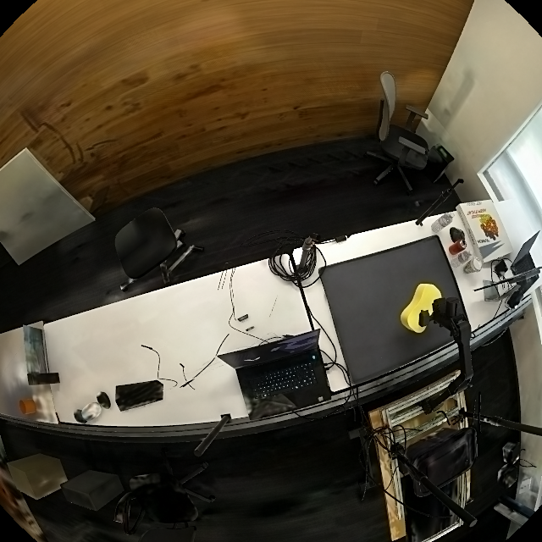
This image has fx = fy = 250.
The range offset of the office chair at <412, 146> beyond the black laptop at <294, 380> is 0.48 metres.
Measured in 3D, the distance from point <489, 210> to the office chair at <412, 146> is 0.77 metres.
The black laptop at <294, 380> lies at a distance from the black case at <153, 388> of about 0.74 metres.
